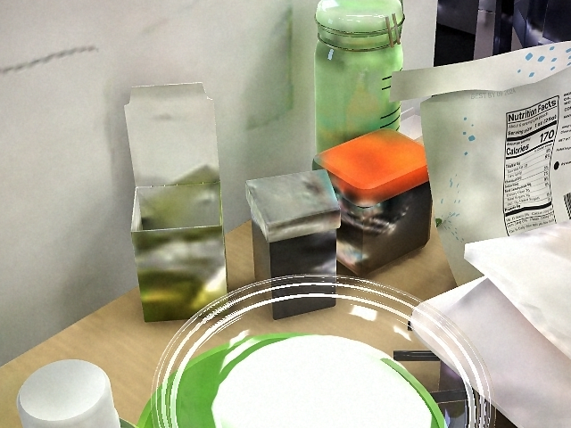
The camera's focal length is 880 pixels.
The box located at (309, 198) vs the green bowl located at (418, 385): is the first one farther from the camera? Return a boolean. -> true
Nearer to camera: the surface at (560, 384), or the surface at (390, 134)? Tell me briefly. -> The surface at (560, 384).
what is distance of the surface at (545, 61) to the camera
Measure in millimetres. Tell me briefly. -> Estimated at 583 millimeters.
